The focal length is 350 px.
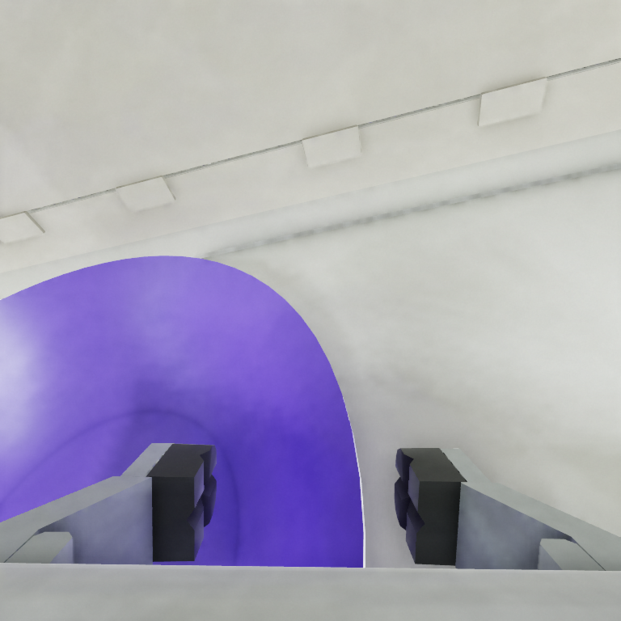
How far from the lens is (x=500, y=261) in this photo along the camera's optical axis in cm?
17.5

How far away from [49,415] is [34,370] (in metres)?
0.02

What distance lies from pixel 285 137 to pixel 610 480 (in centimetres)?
19.3

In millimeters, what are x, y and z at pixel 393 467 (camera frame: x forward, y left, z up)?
(123, -29, -55)

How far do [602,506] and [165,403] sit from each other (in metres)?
0.16

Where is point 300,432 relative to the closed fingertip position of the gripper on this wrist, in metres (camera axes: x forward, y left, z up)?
(0.010, 0.002, 0.006)

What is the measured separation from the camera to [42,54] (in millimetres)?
156

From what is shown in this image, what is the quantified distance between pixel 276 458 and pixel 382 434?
0.04m

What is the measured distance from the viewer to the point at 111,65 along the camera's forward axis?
0.526 feet

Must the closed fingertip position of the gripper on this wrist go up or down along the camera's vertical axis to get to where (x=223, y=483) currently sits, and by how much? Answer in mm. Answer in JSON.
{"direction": "down", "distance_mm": 22}

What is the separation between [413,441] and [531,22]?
18.4 cm

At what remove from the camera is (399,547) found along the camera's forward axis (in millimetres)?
107

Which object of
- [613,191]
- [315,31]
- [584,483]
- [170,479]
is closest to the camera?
[170,479]

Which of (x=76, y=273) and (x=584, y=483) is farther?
(x=76, y=273)

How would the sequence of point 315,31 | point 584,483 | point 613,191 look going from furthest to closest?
point 613,191 > point 315,31 > point 584,483

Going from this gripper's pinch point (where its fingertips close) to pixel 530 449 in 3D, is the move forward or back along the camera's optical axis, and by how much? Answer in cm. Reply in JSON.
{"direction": "forward", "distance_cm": 2.8}

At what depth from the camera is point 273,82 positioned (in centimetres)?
16.7

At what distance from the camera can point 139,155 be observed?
190mm

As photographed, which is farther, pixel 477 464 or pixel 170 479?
pixel 477 464

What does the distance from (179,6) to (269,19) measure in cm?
3.7

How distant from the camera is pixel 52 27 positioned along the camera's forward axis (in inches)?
5.90

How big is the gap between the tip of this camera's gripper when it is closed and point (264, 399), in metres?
0.04

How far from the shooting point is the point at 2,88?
16.5 cm

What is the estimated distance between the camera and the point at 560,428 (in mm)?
119

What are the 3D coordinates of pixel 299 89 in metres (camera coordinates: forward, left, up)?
(0.169, 0.005, 0.106)

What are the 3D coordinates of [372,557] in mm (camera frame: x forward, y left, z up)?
(107, -19, -75)

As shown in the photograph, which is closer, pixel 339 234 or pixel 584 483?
pixel 584 483
